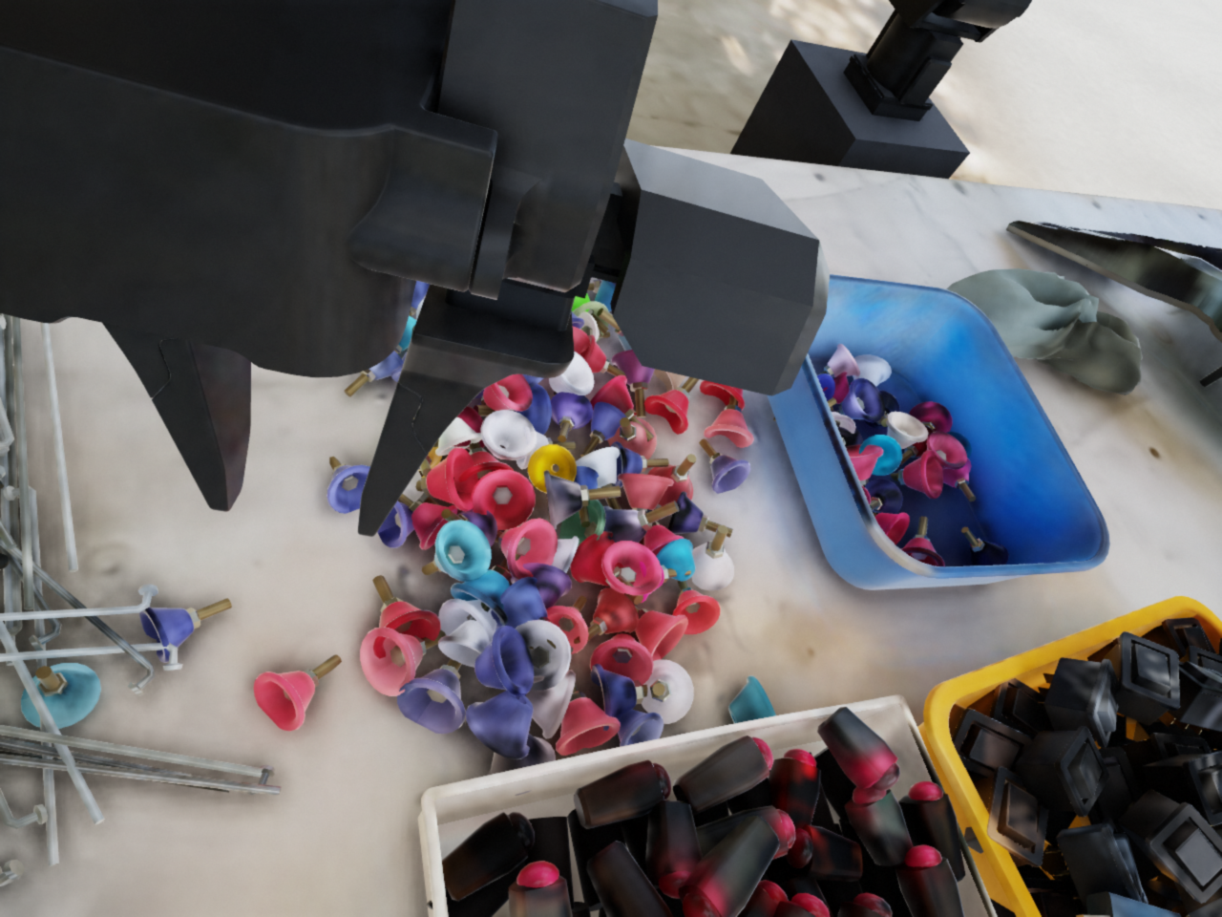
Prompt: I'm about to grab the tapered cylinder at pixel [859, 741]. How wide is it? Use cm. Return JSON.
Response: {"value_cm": 1.9}

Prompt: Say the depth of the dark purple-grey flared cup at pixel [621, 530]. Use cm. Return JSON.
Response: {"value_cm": 33.3}

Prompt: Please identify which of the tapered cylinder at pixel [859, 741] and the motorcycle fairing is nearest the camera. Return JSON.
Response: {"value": "tapered cylinder"}

